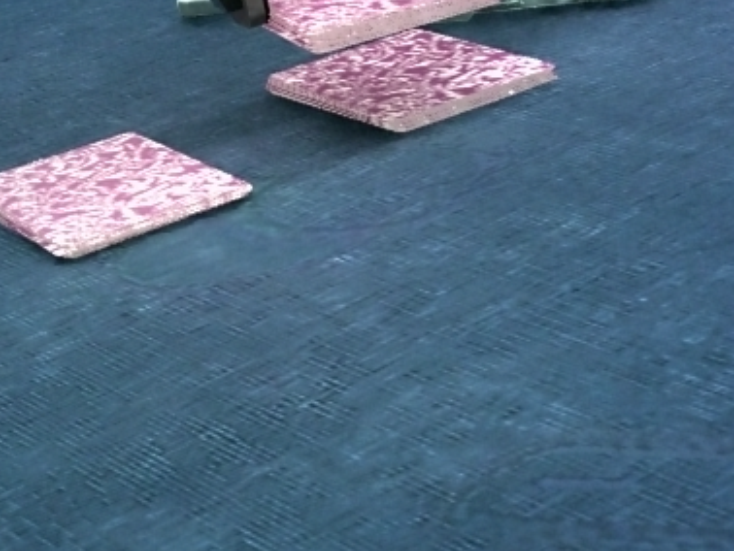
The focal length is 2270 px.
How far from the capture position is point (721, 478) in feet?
1.367

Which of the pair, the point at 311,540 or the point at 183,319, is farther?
the point at 183,319

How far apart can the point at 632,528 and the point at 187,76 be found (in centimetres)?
40.2

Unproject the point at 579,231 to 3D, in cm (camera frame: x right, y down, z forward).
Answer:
(5.2, -1.1, 55.3)

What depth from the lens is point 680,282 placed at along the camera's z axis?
1.672 ft

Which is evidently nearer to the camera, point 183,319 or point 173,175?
point 183,319

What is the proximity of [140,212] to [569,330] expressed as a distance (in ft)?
0.553

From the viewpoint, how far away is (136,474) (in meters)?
0.469

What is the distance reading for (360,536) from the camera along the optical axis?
16.65 inches

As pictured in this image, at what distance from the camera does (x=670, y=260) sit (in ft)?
1.716

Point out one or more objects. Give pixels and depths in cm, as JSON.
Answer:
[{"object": "pink cards", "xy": [422, 66], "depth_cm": 70.7}]

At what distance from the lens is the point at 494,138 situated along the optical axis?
2.093 feet

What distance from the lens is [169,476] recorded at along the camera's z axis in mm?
465

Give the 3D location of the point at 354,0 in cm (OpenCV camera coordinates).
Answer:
(-0.4, -8.0, 65.4)

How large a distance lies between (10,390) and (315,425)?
0.090m

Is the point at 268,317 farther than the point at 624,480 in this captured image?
Yes

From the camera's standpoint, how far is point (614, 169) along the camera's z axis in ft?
1.941

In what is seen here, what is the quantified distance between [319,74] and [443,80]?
5.1 cm
